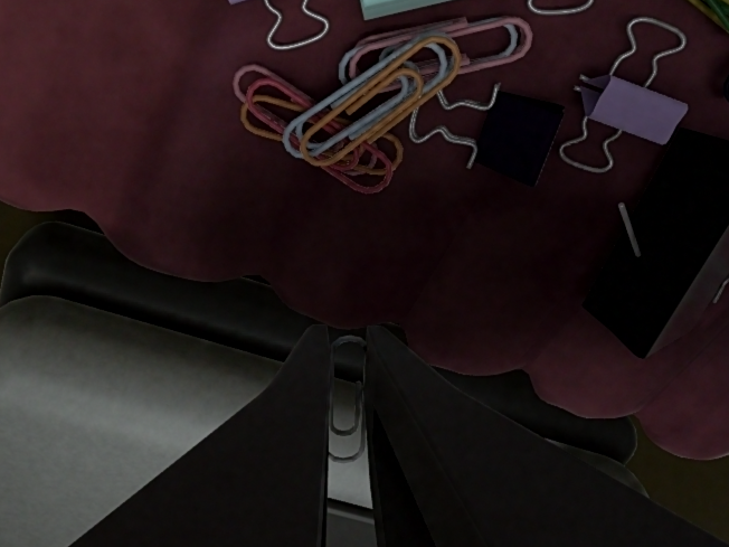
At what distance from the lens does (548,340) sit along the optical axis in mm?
150

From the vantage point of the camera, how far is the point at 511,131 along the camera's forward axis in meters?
0.115

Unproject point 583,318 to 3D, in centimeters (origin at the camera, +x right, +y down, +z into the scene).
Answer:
(4.6, 0.9, 14.7)

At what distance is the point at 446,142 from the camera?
121mm

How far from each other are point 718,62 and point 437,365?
7.9 centimetres

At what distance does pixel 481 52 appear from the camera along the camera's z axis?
11.2 centimetres

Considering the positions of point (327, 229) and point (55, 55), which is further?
point (327, 229)

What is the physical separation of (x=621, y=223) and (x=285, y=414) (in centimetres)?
8.7

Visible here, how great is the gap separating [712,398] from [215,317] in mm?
344

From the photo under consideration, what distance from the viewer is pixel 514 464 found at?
6.3 cm

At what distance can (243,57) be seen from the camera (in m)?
0.110

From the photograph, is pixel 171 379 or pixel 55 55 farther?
pixel 171 379

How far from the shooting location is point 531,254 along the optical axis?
0.134m

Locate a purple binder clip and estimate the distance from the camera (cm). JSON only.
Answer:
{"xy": [638, 105], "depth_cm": 10.9}

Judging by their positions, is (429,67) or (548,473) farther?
(429,67)

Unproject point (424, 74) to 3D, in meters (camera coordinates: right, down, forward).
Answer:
(0.010, -0.032, 0.107)

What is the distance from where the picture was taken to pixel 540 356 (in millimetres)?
153

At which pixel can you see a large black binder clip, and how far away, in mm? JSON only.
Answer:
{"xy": [692, 223], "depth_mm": 118}

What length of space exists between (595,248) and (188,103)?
0.083 metres
